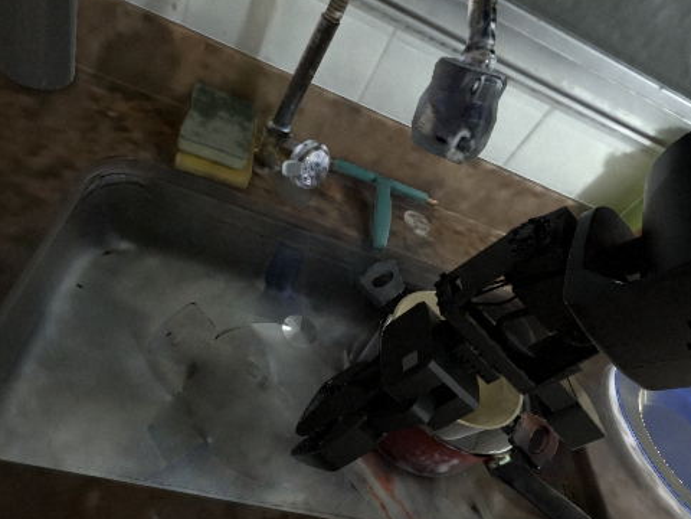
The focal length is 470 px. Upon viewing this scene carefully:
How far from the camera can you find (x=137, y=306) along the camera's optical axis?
1.676 feet

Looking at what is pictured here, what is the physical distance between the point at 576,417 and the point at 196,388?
1.152 ft

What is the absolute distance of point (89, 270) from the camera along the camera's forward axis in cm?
51.2

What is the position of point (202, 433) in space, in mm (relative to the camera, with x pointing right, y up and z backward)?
(-144, -172, -450)

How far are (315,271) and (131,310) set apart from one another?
221 millimetres

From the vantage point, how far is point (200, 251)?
57.0 cm

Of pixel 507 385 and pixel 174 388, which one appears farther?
pixel 507 385

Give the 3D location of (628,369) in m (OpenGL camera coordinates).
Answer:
(0.146, -0.058, -0.252)

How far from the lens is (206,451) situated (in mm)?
440

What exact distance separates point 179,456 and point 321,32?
1.362 ft

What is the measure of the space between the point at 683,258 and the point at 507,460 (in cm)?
34.4

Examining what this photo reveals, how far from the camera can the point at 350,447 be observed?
35.8 cm

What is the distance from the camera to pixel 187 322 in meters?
0.526

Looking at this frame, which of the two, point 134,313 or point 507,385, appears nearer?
point 134,313

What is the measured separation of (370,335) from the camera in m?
0.638

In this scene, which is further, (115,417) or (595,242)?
(115,417)

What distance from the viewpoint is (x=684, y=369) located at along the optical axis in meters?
0.238
